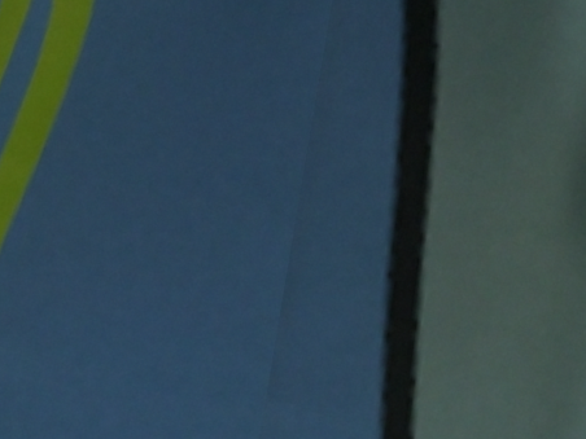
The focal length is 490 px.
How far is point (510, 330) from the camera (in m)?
0.090
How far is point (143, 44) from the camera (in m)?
0.086
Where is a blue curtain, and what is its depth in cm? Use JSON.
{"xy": [174, 350], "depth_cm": 7.6}
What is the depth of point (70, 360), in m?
0.080
